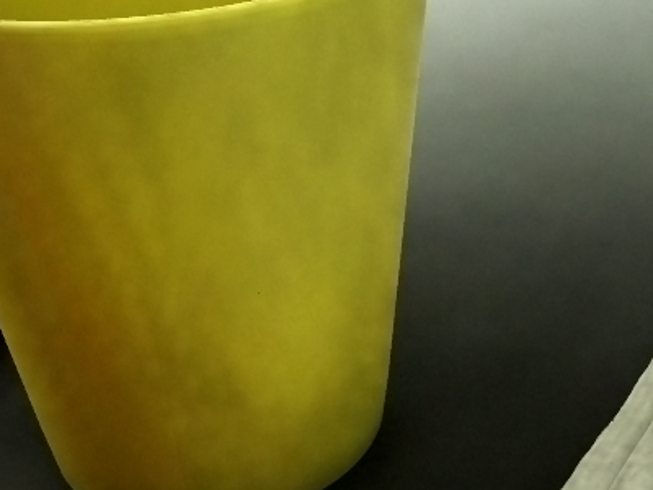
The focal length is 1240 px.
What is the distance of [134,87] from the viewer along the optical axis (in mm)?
146

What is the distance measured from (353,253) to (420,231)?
0.331ft

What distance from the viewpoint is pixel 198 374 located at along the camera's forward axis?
172mm

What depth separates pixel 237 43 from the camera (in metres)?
0.146

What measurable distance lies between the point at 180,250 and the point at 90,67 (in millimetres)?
27

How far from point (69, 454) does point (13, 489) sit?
0.020m

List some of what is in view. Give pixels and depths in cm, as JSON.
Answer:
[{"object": "yellow cup", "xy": [222, 293], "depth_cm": 16.5}]

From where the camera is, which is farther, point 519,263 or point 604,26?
point 604,26

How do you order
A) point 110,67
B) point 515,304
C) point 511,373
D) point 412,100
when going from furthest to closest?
point 515,304 → point 511,373 → point 412,100 → point 110,67

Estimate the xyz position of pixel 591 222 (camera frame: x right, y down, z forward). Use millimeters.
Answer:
(58, -5, 269)

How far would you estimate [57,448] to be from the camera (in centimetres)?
19.5

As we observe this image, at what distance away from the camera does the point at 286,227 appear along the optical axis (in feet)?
0.535

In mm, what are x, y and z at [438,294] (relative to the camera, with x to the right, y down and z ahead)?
(22, 10, 248)

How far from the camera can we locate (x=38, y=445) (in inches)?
8.53

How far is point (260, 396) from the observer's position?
0.581 ft

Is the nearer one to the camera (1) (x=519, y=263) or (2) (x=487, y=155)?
(1) (x=519, y=263)

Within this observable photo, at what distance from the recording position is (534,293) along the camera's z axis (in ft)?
0.803

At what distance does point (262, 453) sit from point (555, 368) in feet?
0.208
